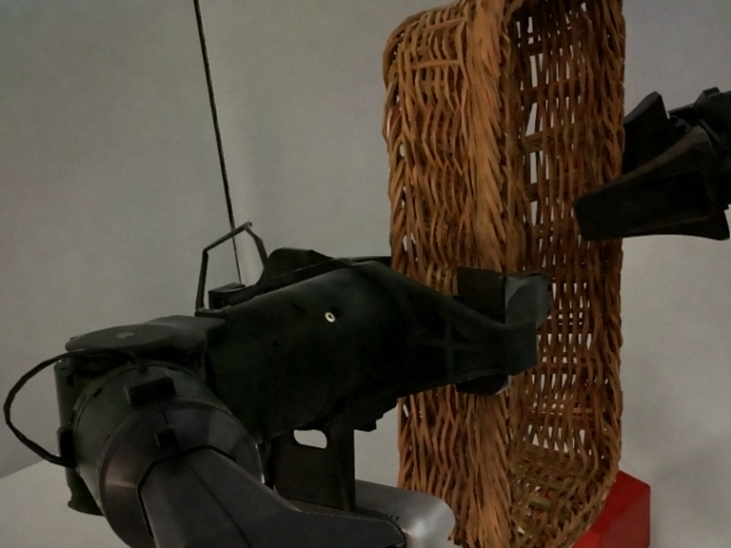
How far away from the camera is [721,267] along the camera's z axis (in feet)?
4.681

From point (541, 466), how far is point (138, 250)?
30.3 cm

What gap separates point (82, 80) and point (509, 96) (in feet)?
0.852

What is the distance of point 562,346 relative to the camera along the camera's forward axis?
1133 mm

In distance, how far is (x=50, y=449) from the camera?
1.338m

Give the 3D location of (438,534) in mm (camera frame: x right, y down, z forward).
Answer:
(31, 110, 899)

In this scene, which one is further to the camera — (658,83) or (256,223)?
(658,83)

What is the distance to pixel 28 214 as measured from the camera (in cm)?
123.3

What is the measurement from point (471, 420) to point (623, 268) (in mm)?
474

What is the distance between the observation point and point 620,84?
1.106 metres

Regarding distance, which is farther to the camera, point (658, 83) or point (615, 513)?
point (658, 83)

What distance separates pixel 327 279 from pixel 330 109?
41.3 cm

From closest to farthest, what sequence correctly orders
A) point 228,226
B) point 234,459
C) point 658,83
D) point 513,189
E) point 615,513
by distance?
1. point 234,459
2. point 513,189
3. point 615,513
4. point 228,226
5. point 658,83

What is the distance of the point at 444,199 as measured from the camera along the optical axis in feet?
3.201

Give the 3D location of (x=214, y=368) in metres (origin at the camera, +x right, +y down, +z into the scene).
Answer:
(-0.058, 0.036, 0.817)

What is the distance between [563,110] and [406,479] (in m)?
0.219

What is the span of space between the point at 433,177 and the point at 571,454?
0.226 metres

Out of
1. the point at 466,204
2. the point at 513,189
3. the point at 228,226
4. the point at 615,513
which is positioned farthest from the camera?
the point at 228,226

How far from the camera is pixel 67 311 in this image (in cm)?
128.6

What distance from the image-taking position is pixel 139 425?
71.8 cm

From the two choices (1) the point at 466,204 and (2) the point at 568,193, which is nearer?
(1) the point at 466,204

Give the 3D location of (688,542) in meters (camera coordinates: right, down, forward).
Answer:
(0.188, 0.156, 1.238)

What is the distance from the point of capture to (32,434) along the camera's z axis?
1324 mm
